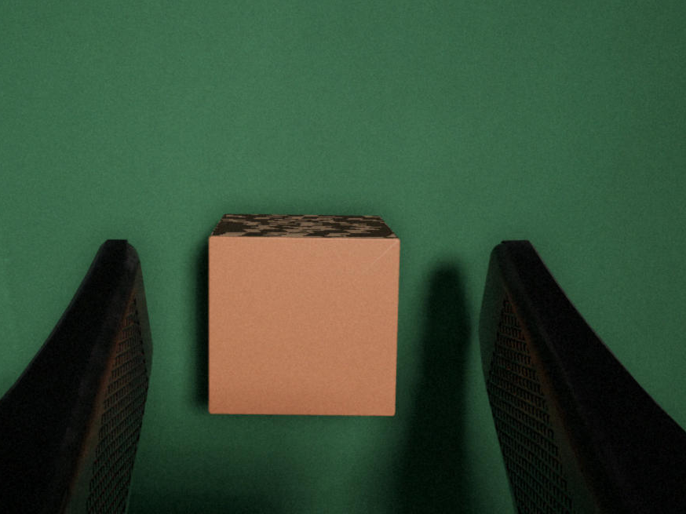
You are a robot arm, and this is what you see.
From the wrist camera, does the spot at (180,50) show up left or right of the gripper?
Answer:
That's left.
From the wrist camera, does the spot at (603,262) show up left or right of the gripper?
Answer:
That's right.
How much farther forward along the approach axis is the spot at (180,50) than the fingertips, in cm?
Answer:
4.3 cm from the fingertips.
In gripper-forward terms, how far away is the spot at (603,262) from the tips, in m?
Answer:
Around 0.020 m to go.
